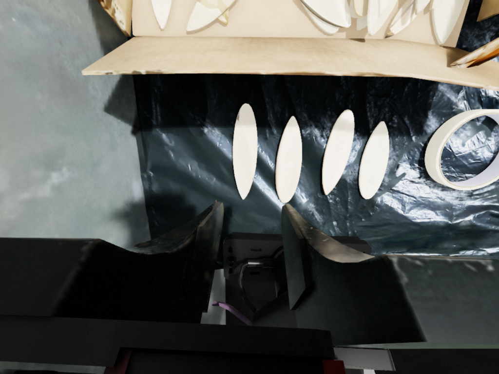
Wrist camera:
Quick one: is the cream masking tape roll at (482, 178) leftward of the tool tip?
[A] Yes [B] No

B

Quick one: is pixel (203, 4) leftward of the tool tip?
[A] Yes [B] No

A

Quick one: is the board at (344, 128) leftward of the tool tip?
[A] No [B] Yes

A

